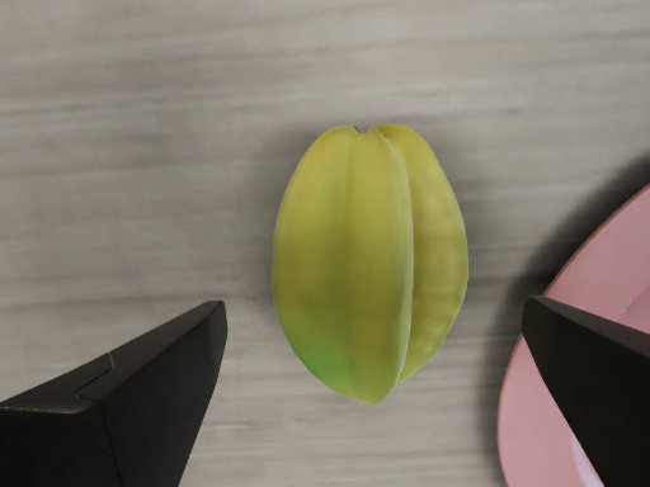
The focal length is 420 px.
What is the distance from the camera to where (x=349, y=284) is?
11.8 cm

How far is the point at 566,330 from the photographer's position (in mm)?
90

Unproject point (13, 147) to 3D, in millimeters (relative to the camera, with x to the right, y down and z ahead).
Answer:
(-111, -34, 151)

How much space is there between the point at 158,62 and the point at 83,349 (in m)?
0.124

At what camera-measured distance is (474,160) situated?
0.150 meters

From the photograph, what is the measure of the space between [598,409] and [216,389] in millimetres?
151

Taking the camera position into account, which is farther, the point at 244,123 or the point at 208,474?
the point at 208,474

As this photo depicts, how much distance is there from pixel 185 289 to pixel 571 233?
0.152 m

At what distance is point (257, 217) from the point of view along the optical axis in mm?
159

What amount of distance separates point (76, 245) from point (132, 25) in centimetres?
8.4

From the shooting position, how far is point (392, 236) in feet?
0.344

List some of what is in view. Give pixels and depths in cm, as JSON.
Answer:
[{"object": "starfruit", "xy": [348, 240], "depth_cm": 11.4}]

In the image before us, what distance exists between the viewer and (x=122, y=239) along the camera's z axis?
16.3 cm

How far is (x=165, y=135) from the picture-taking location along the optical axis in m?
0.149

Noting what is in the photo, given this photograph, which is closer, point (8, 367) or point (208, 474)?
point (8, 367)

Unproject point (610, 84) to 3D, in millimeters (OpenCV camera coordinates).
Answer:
(95, -53, 141)

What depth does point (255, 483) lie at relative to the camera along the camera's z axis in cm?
21.0
